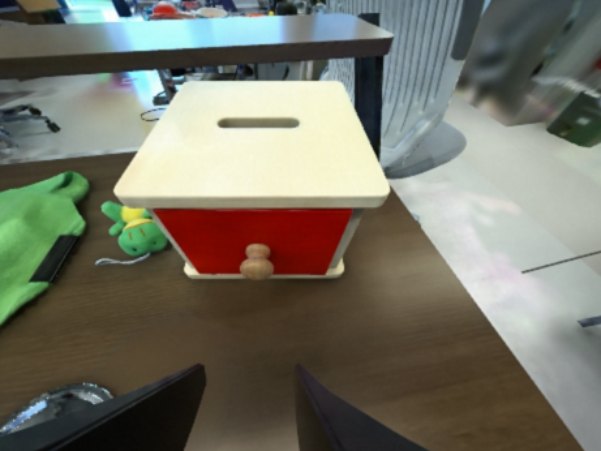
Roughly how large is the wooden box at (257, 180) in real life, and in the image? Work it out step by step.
True span ≈ 14.7 cm
Endpoints: (118, 180), (387, 180)
Span in the image = 387 - 118 = 269 px
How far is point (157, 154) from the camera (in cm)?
12.9
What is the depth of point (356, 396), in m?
0.15
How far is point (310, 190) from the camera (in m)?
0.11
